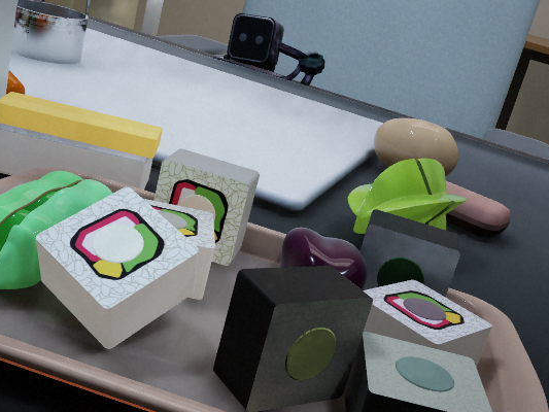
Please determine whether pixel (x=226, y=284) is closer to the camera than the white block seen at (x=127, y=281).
no
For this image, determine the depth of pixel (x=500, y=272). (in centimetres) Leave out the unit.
41.3
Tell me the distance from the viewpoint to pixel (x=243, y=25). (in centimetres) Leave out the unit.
79.5
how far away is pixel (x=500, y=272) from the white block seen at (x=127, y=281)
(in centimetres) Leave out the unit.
23.8
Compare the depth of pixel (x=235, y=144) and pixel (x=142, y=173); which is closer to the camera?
pixel (x=142, y=173)
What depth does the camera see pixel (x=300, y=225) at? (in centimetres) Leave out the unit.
40.5
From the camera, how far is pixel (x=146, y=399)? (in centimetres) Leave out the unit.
20.9
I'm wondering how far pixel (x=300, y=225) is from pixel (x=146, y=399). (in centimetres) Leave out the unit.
20.5
